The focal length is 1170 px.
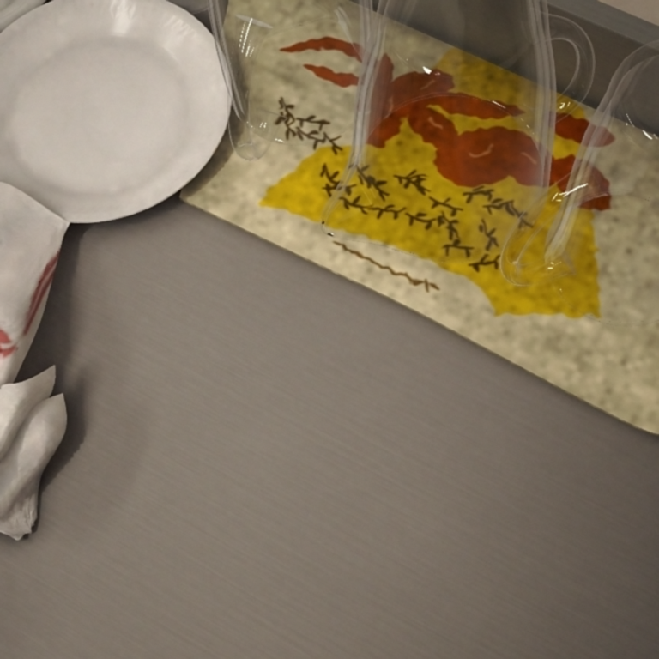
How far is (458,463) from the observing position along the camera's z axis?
84.1 cm

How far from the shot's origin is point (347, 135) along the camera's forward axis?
947 millimetres

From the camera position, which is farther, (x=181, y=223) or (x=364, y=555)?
(x=181, y=223)

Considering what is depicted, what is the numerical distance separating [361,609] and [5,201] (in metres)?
0.406

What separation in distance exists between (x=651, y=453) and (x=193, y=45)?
0.491m

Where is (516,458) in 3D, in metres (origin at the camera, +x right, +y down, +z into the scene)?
(0.134, 0.092, 0.840)

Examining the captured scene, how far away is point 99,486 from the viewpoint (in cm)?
84.9

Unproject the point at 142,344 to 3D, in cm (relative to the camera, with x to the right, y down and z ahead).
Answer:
(-14.2, 1.1, 89.0)

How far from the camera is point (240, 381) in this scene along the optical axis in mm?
874

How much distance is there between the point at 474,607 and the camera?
2.629 ft

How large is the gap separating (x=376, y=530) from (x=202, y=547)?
12.3cm

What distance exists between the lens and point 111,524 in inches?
32.96

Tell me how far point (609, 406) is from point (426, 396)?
0.434ft

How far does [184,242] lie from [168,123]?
0.109 m

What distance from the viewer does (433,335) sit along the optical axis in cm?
88.0

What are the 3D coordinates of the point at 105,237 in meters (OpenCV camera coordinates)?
(-0.177, -0.073, 0.927)

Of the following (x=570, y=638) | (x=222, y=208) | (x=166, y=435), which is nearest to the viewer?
(x=570, y=638)

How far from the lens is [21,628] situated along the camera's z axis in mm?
812

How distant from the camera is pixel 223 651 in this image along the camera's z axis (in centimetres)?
79.9

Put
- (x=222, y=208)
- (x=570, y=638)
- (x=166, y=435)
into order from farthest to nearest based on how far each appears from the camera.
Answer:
(x=222, y=208) > (x=166, y=435) > (x=570, y=638)

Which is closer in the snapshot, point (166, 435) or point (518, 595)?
point (518, 595)

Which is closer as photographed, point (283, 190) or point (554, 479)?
point (554, 479)

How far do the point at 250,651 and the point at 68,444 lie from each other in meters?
0.203
